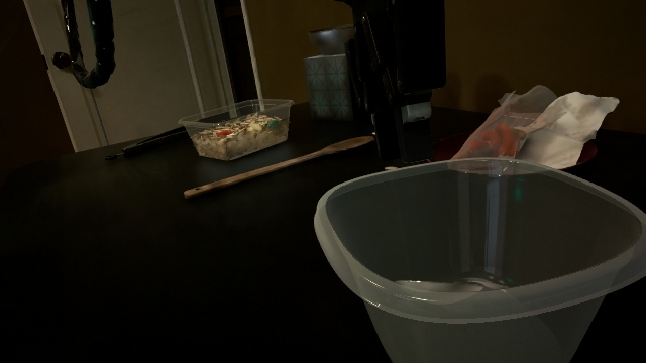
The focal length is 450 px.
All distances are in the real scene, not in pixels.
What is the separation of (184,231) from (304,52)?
1.033m

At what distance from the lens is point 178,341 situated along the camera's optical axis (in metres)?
0.313

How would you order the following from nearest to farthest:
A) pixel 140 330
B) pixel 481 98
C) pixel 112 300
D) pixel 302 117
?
1. pixel 140 330
2. pixel 112 300
3. pixel 481 98
4. pixel 302 117

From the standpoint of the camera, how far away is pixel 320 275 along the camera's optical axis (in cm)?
37.0

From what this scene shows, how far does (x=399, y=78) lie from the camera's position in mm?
273

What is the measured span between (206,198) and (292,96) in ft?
3.458

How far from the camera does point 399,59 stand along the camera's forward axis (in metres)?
0.267

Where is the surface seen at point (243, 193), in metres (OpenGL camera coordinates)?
(-0.103, -0.015, -0.586)

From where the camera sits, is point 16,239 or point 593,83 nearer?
point 16,239

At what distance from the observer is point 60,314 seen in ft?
1.204

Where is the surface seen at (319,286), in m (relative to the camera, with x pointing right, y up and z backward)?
(-0.003, -0.083, -0.354)

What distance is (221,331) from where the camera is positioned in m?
0.317

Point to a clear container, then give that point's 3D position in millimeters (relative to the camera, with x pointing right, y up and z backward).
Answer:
(240, 134), at (-135, 77, -738)

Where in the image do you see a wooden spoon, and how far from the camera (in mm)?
(198, 191), 595 mm

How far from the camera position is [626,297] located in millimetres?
294

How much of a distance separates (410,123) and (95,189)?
569mm

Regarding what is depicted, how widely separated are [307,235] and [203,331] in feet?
0.497

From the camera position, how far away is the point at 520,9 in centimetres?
70.9

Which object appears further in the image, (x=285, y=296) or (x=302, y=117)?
(x=302, y=117)
